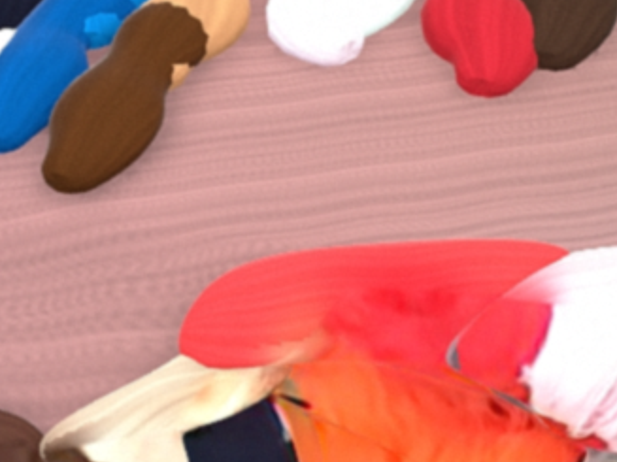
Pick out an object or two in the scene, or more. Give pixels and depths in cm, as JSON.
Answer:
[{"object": "coral-red yarn skein", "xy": [406, 297], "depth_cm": 148.3}, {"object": "pale pink yarn", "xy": [600, 313], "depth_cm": 144.4}]

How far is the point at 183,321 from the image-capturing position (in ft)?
5.057

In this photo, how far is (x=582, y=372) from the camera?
1444 mm

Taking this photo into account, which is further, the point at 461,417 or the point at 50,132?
the point at 50,132

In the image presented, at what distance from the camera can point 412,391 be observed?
1510mm

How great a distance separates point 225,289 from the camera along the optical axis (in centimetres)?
152.4

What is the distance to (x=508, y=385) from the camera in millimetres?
1454

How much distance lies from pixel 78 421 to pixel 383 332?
9.07 inches

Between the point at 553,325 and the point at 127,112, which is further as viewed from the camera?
the point at 127,112

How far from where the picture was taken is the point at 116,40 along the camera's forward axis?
69.95 inches

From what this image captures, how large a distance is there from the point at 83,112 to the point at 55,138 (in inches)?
1.22

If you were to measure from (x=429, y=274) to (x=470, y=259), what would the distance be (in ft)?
0.102

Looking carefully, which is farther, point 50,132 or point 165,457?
point 50,132

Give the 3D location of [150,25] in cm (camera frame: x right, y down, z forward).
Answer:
(-13.3, -17.3, 176.9)

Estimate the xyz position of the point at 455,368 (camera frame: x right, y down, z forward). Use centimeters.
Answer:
(10.2, 9.6, 146.9)

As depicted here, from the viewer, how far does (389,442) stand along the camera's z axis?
151.1cm

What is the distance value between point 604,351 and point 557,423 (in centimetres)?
6.4

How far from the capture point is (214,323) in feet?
4.978
